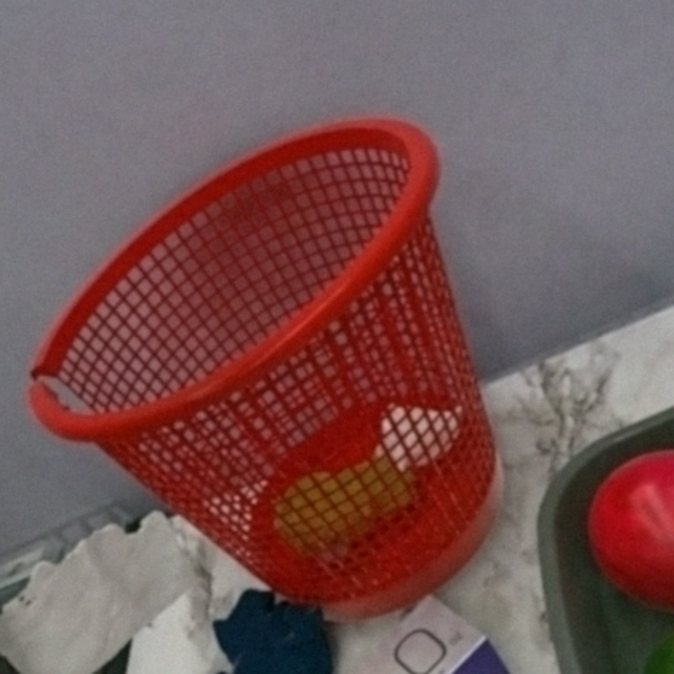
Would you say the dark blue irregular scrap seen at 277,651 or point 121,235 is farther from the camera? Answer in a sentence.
Point 121,235 sits farther back.

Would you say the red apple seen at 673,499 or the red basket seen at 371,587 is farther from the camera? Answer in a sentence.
The red basket sits farther back.

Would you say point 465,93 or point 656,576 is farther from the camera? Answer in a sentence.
Point 465,93 sits farther back.

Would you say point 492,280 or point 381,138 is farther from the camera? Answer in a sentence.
Point 492,280 sits farther back.

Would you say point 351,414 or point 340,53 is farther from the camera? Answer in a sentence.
Point 351,414 sits farther back.

